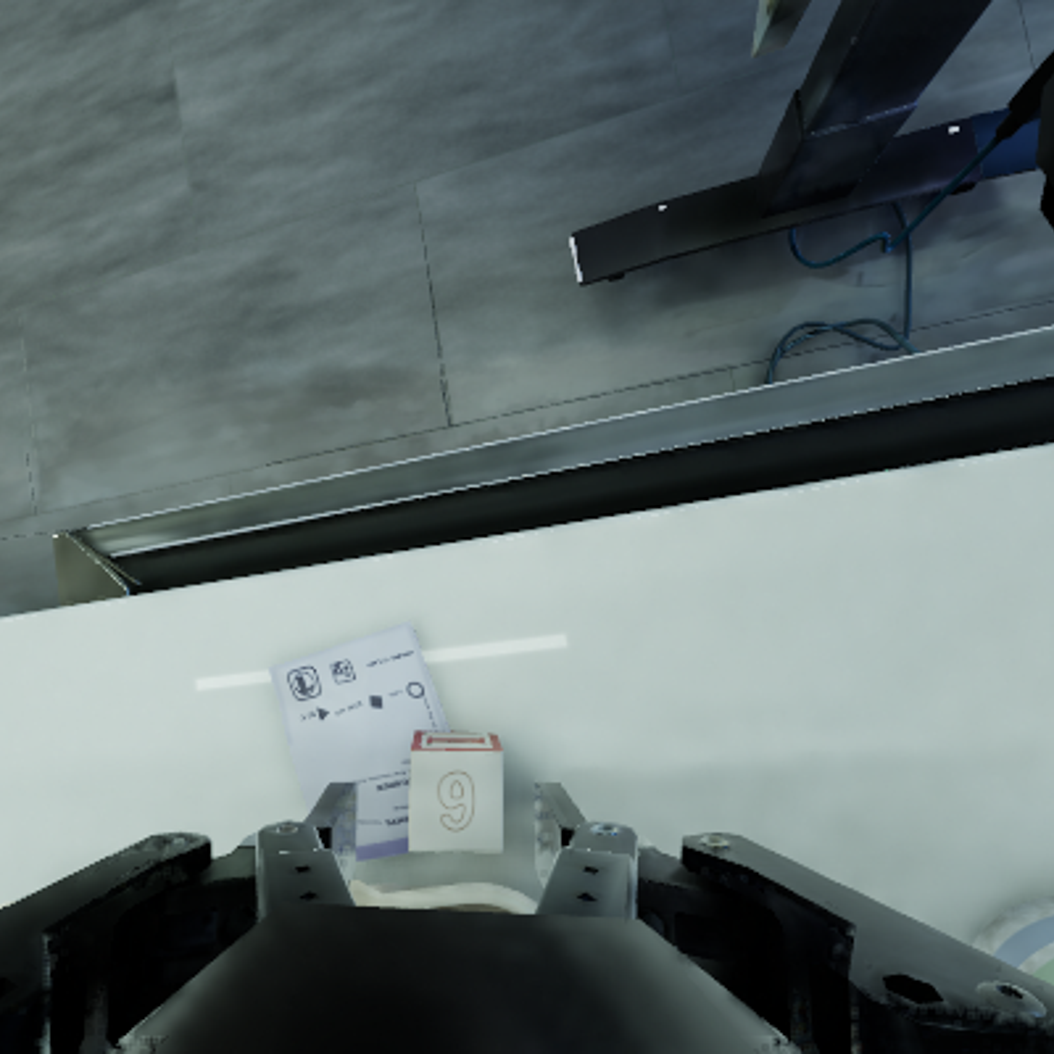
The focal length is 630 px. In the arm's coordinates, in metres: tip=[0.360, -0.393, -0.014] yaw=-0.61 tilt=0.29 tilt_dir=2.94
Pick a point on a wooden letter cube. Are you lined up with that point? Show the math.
Wooden letter cube: pixel (443, 778)
Spot straight below the gripper: (468, 779)
Gap right in the image ≈ -0.007 m
Gap up in the image ≈ 0.000 m
Image right, in the arm's axes = (cos(yaw), sin(yaw)) = (cos(-0.61), sin(-0.61)) = (0.820, -0.573)
Image up, in the arm's axes = (-sin(yaw), cos(yaw)) = (0.573, 0.820)
Move = gap right × image right + gap up × image up = -0.007 × (0.820, -0.573) + 0.000 × (0.573, 0.820) = (-0.006, 0.004) m
Goal = tip + move = (0.360, -0.393) + (-0.006, 0.004) = (0.354, -0.389) m
Distance to move = √((-0.006)² + 0.004²) = 0.007 m
Lined up (within 0.02 m)? 0.007 < 0.02, so yes
